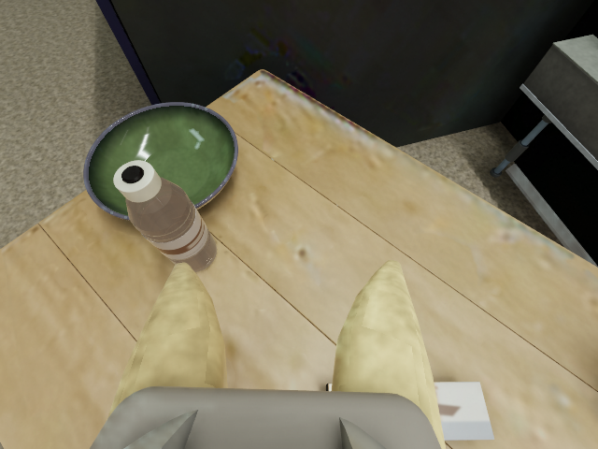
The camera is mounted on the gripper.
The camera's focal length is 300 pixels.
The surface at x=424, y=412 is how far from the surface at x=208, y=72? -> approximately 707 mm
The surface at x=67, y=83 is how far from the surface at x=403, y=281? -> approximately 1609 mm
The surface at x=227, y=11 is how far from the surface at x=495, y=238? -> approximately 588 mm
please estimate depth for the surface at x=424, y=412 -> approximately 71 mm
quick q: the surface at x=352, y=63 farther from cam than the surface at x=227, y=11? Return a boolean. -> true
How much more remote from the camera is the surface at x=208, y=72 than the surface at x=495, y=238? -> approximately 222 mm
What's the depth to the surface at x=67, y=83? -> approximately 1235 mm
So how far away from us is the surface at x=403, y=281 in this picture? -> approximately 133 mm
